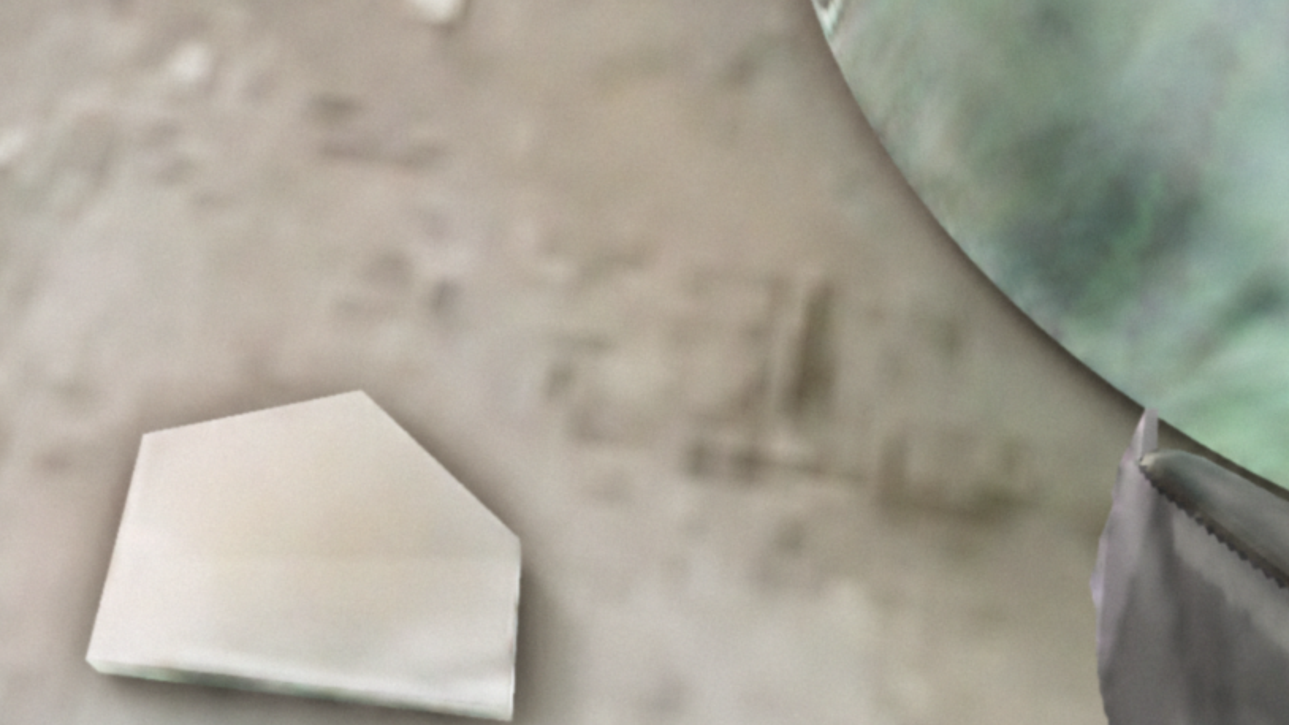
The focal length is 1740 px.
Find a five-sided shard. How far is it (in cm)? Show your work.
Location: (312, 556)
Edges: (122, 519), (520, 566)
Apparent size = sqrt((520 - 122)^2 + (566 - 519)^2) = 401 px
Real size: about 5.6 cm
Depth = focal length * real size / apparent size = 1740 * 5.6 / 401 = 24.3 cm
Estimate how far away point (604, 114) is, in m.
0.28
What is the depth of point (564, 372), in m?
0.26
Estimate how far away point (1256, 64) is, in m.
0.18
